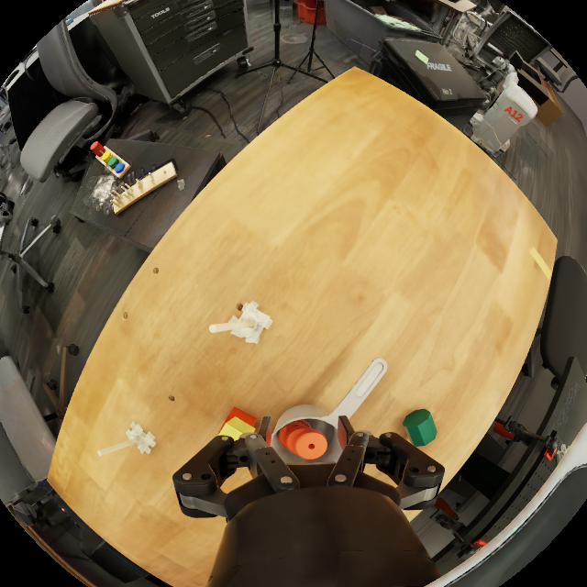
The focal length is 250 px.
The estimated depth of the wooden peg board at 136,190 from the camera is 56.2cm.
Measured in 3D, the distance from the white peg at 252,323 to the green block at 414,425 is 24.1cm.
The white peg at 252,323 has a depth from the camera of 28.7cm.
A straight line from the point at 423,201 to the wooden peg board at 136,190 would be 70.5cm long.
